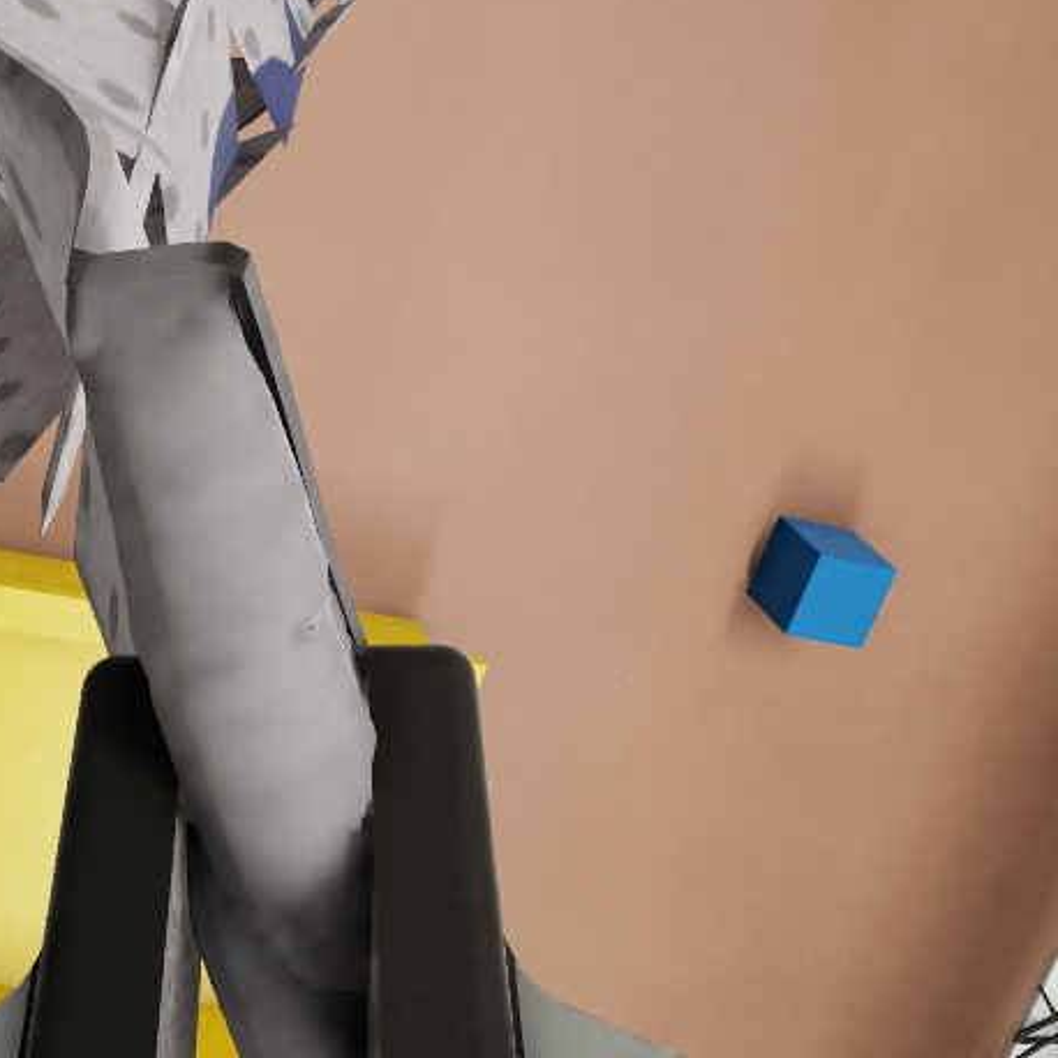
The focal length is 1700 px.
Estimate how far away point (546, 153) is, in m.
0.83
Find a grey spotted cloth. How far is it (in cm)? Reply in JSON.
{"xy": [65, 262], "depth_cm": 16.9}
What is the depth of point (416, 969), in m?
0.08
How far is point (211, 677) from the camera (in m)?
0.09
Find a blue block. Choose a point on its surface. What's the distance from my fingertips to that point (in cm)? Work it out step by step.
Where the fingertips would meet: at (282, 763), depth ≈ 10.7 cm
Blue block: at (830, 567), depth ≈ 90.8 cm
Ahead = object depth - fingertip depth = 90.8 - 10.7 = 80.1 cm
Right of the fingertips ≈ 27.5 cm
Down from the fingertips ≈ 1.8 cm
Total distance = sqrt(ahead^2 + right^2 + down^2) = sqrt(80.1^2 + 27.5^2 + 1.8^2) = 84.7 cm
